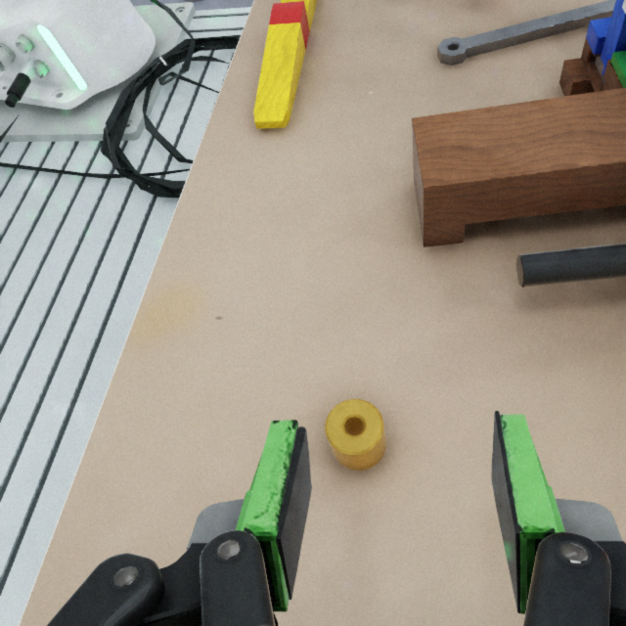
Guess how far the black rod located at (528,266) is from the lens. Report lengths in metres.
0.272
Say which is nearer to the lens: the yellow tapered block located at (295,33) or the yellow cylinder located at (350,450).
yellow cylinder
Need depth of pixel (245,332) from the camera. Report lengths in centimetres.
32.4
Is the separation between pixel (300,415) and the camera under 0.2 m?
Nope.
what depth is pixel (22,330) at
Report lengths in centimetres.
52.5
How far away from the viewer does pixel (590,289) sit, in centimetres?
30.3
